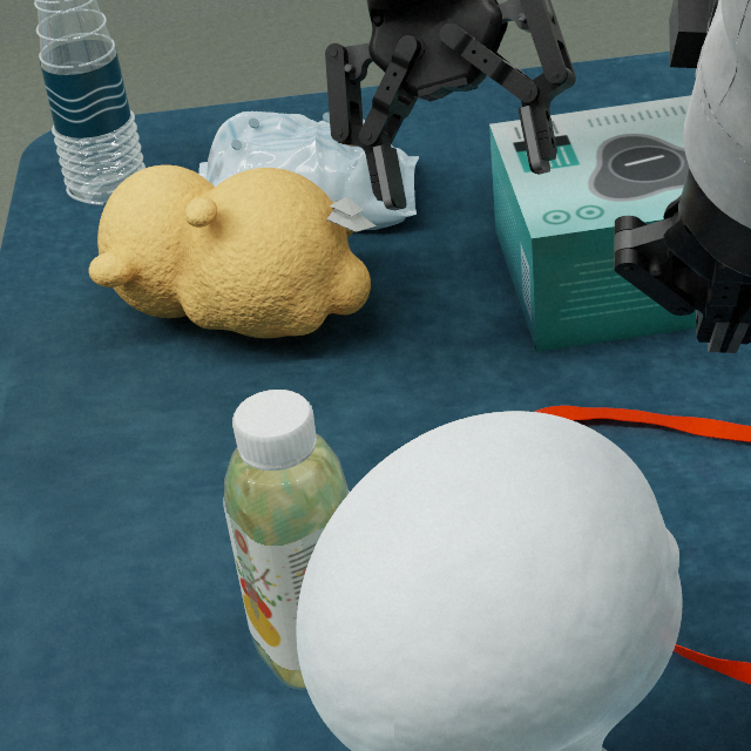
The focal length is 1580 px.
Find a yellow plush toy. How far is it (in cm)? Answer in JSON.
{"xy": [282, 258], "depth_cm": 107.1}
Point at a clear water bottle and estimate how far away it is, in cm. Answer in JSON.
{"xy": [94, 168], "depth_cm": 129.5}
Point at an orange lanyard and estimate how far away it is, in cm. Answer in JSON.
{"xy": [714, 431], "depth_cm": 101.7}
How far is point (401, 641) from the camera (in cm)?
59.7
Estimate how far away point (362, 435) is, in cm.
105.2
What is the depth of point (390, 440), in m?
1.045
